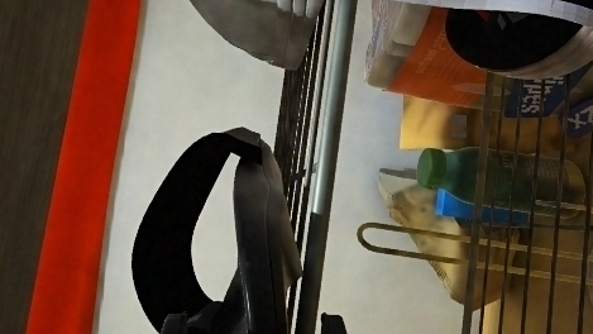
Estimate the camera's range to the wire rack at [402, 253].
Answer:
560 mm
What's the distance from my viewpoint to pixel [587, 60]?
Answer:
350 mm
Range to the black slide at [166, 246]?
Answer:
330 mm
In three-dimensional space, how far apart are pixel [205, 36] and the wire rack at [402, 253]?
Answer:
541 mm
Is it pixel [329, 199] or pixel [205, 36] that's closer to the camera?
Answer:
Pixel [329, 199]
